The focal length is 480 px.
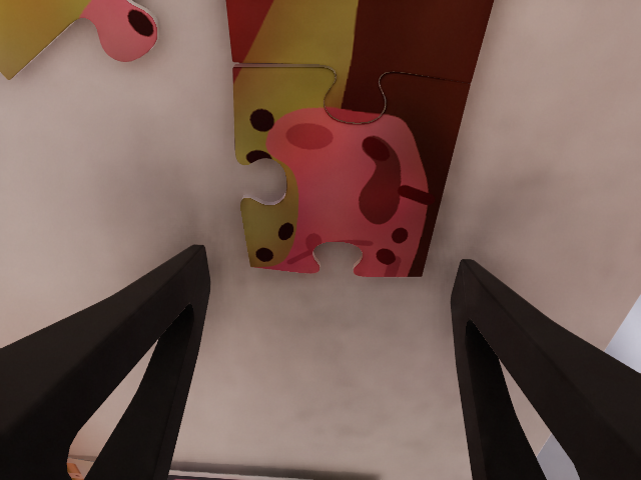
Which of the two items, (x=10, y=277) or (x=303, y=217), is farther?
(x=10, y=277)

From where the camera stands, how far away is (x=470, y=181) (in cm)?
11.0

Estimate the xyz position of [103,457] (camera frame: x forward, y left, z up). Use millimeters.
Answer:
(94, 42, -43)

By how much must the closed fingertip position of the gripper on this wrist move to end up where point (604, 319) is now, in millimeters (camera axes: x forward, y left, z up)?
(18, -78, -15)

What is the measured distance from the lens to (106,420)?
0.598 ft

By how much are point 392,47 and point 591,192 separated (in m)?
0.059

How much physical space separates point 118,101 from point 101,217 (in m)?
0.033

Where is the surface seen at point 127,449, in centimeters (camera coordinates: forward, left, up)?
(9.4, 3.8, -4.1)

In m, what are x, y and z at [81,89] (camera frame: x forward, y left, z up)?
(0.101, 0.050, 0.032)

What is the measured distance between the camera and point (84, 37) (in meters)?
0.094

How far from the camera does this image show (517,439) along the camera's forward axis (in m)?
0.096

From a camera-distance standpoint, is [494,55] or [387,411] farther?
[387,411]

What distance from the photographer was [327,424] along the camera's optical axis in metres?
0.177

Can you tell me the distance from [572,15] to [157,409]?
110 mm

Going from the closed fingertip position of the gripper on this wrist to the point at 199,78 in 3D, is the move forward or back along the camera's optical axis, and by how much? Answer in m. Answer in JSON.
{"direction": "back", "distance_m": 0.020}

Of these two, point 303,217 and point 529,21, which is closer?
point 529,21

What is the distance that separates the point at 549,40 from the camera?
0.091 metres

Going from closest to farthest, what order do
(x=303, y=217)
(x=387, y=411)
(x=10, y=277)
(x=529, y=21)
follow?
(x=529, y=21) < (x=303, y=217) < (x=10, y=277) < (x=387, y=411)

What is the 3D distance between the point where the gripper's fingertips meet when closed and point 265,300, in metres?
0.028

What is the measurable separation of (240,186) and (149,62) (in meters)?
0.033

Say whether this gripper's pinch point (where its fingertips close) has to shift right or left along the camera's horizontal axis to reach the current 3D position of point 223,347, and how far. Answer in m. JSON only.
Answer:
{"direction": "left", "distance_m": 0.033}

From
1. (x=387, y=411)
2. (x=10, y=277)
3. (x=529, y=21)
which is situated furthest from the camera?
(x=387, y=411)

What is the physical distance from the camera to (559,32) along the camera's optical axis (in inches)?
3.53

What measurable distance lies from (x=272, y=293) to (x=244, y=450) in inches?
3.55

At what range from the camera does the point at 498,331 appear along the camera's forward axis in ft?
0.288

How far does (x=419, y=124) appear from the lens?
10.0 centimetres

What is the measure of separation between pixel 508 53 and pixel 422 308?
0.072 metres
